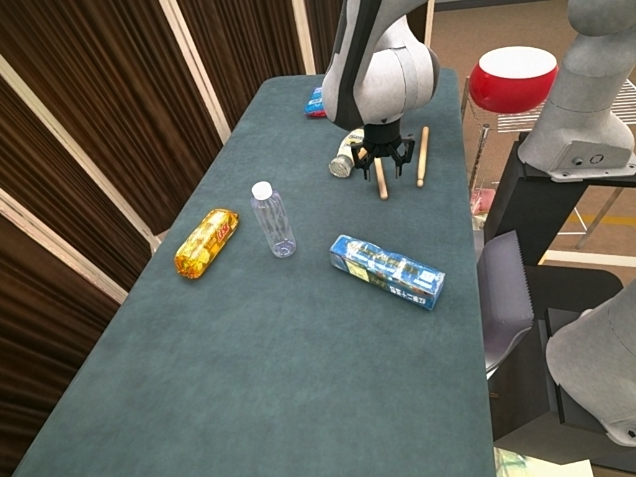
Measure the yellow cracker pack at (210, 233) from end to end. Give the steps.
Actual size ≈ 18.3 cm
Edges: (181, 273), (228, 210)
Apparent size = √((228 - 181)² + (273 - 210)²) = 79 px
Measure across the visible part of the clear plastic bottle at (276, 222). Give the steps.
Actual size ≈ 5.5 cm
Edges: (261, 228), (288, 219)
Apparent size = √((288 - 261)² + (228 - 219)²) = 28 px
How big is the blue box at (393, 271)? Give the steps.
Actual size ≈ 21.1 cm
Edges: (332, 244), (439, 292)
Apparent size = √((439 - 332)² + (292 - 244)²) = 117 px
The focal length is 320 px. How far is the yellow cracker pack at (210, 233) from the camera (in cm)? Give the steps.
Distance from the camera = focal length × actual size / apparent size = 320 × 18.3 / 79 = 74.1 cm
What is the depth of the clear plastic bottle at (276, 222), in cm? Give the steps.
Distance from the camera = focal length × actual size / apparent size = 320 × 5.5 / 28 = 62.9 cm
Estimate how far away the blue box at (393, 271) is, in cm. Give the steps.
Distance from the camera = focal length × actual size / apparent size = 320 × 21.1 / 117 = 57.7 cm
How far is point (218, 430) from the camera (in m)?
0.50
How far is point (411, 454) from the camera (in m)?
0.44
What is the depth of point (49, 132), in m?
1.02
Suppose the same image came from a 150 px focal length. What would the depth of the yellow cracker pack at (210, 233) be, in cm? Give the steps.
Distance from the camera = focal length × actual size / apparent size = 150 × 18.3 / 79 = 34.7 cm
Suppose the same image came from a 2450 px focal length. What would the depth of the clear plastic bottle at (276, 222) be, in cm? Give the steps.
Distance from the camera = focal length × actual size / apparent size = 2450 × 5.5 / 28 = 481.2 cm
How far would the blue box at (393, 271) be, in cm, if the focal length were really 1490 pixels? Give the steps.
Distance from the camera = focal length × actual size / apparent size = 1490 × 21.1 / 117 = 268.7 cm
